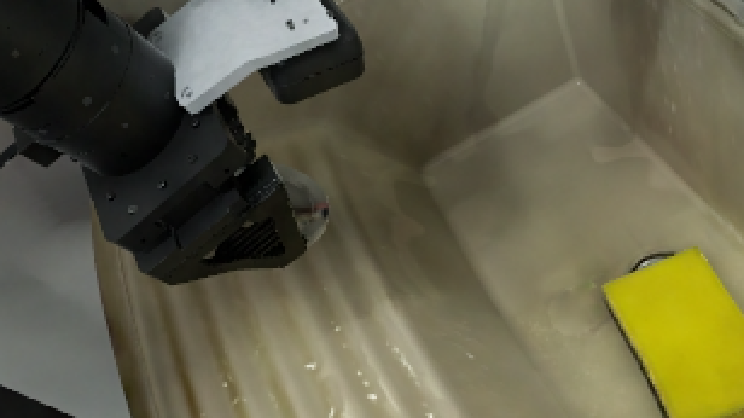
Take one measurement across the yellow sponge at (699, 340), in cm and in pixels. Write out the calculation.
Actual size ~ 7.7 cm
Edge pixels: (640, 371), (743, 318)
Apparent size = sqrt((743 - 640)**2 + (371 - 318)**2) = 116 px
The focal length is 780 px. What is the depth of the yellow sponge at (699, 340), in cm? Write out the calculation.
Depth = focal length * actual size / apparent size = 780 * 7.7 / 116 = 51.8 cm
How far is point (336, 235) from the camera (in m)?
0.542
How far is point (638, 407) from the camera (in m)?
0.542
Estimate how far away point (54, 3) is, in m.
0.266
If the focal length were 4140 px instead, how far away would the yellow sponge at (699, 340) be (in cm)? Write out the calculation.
Depth = focal length * actual size / apparent size = 4140 * 7.7 / 116 = 274.8 cm
